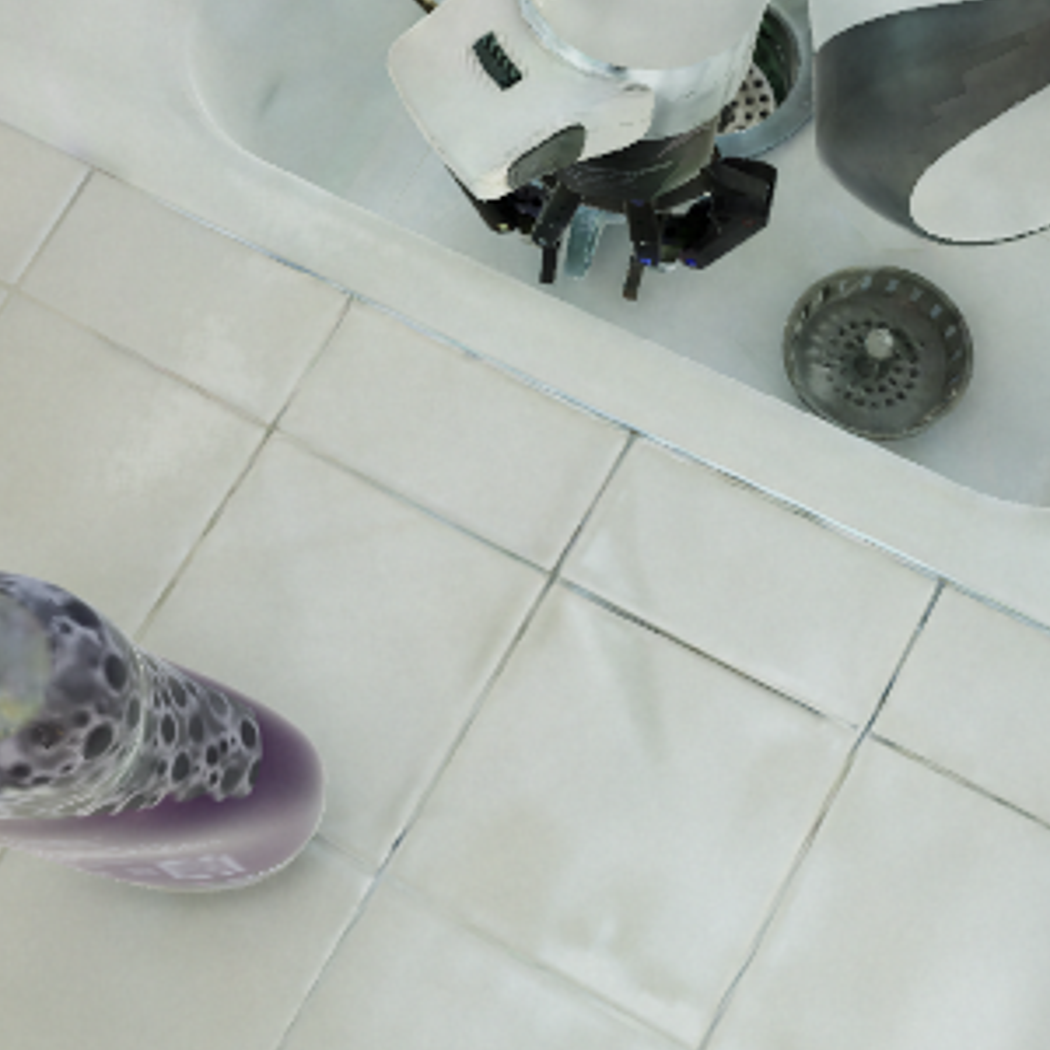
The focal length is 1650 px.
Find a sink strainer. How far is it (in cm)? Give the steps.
Location: (869, 372)
Endpoints: (812, 285), (944, 417)
Span in the image = √((944 - 812)² + (417 - 285)²) = 187 px
True span ≈ 8.3 cm
Depth = focal length × true span / span in the image = 1650 × 8.3 / 187 = 73.2 cm
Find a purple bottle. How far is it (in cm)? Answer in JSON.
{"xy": [64, 694], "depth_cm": 33.2}
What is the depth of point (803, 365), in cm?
74.7
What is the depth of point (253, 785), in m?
0.422
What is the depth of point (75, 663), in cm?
33.5
